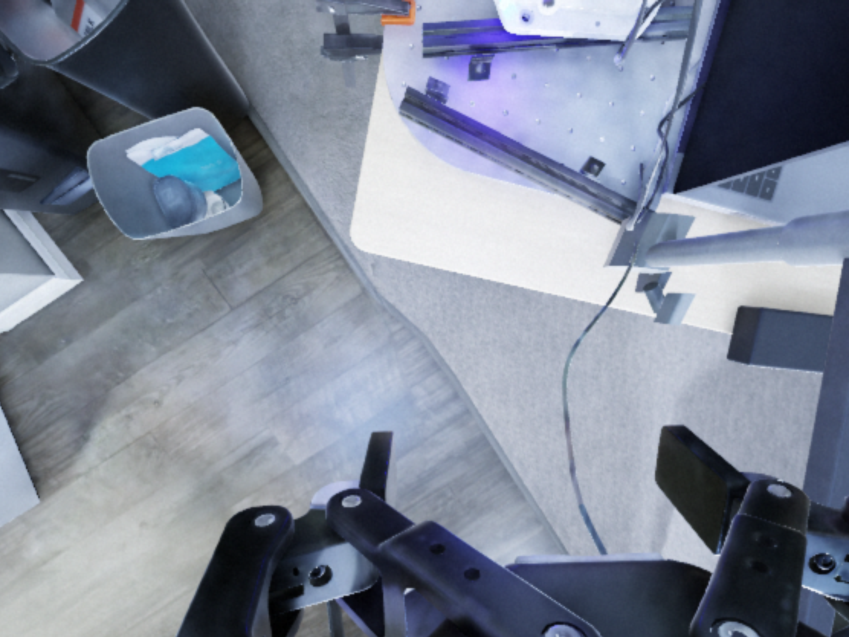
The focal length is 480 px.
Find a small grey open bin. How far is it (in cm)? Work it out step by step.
Position in the image: (127, 179)
Edge pixels: (100, 203), (240, 156)
Span in pixels = √((240 − 100)² + (203 − 156)²) = 148 px
Physical span ≈ 29.4 cm
Depth = focal length × physical span ÷ span in pixels = 480 × 29.4 ÷ 148 = 95.4 cm
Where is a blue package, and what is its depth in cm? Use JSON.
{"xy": [217, 168], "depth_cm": 114.1}
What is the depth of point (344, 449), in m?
1.39
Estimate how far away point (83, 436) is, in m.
1.32
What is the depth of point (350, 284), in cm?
131.2
